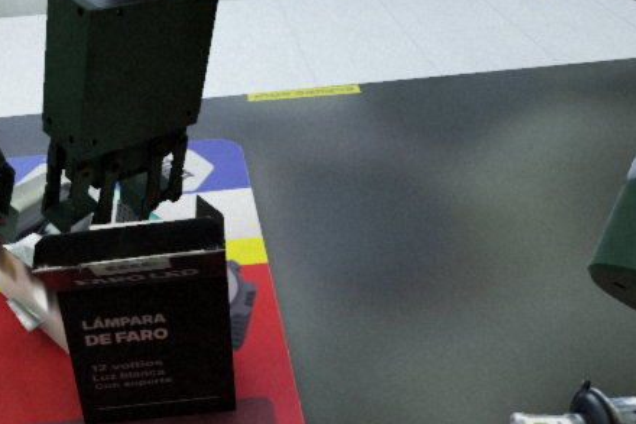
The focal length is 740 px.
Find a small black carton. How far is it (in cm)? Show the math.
Location: (142, 316)
Opposite edges: (62, 318), (229, 301)
Size in the image = √((229 - 62)² + (318 - 301)²) = 168 px
Real size ≈ 9.2 cm
Distance = focal length · real size / size in the image = 740 · 9.2 / 168 = 40.5 cm
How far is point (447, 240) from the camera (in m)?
0.592
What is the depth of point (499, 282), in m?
0.547
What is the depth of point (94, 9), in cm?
37.9
